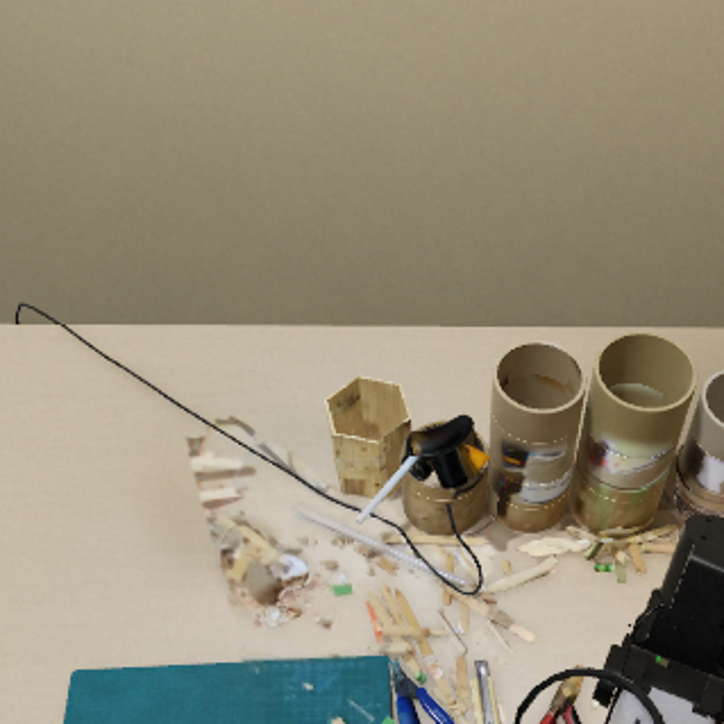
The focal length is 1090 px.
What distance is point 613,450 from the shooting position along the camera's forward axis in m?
1.00

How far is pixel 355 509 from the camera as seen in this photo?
1.14 m

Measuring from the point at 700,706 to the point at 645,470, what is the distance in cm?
37.7

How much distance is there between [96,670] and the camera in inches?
41.15

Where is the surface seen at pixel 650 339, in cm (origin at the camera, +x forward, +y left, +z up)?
(100.3, -27.2, 2.1)

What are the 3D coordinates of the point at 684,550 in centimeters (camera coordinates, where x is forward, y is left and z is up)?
(73.0, -22.4, -13.2)

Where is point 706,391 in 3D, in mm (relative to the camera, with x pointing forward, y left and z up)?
(1010, -331, -28)

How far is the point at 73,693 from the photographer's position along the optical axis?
1.03 metres

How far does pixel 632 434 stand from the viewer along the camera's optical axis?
3.187 feet

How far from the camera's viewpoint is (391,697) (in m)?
1.01

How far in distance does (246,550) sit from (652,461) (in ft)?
1.37

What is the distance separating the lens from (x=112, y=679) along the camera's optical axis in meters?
1.04

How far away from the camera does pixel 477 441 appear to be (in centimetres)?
109.7

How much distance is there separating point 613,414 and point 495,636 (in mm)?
255

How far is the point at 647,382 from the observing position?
104.7cm
